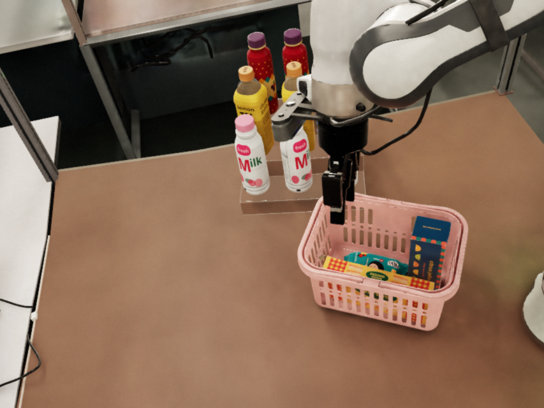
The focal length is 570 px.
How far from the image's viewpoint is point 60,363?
1.097 meters

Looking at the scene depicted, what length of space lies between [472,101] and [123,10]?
1295mm

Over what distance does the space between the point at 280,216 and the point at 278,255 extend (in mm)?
112

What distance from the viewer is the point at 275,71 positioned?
9.028 feet

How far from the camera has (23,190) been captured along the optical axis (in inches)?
57.55

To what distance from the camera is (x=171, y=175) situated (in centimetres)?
142.8

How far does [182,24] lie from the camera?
2.005m

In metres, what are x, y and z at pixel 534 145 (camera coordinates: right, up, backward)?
(0.624, 0.140, -1.339)

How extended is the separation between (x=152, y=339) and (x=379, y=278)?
45.5 cm

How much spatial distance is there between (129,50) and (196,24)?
25.25 inches

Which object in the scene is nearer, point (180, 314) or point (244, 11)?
point (180, 314)

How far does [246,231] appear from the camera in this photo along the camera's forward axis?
1.267 m

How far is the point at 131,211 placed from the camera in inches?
53.48

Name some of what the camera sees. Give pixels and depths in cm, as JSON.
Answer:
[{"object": "white bottle", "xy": [250, 150], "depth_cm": 118.5}, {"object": "blue snack box", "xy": [433, 243], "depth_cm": 96.3}, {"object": "pink basket", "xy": [391, 219], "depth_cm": 109.2}]

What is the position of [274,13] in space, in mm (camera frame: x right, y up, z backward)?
(12, 854, -2540)

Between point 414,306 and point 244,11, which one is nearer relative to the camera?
point 414,306

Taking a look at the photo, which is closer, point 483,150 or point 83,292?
point 83,292

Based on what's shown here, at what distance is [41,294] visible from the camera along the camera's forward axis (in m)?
1.220
